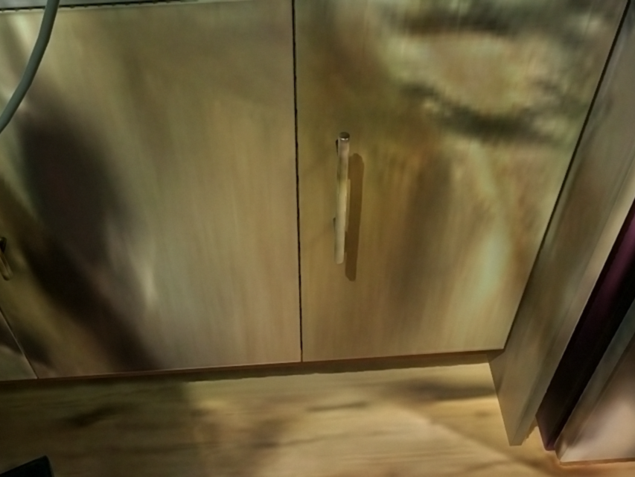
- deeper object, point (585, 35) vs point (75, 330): Point (75, 330).
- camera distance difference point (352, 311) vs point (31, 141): 28.9 cm.
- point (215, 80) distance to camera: 75.5 cm.
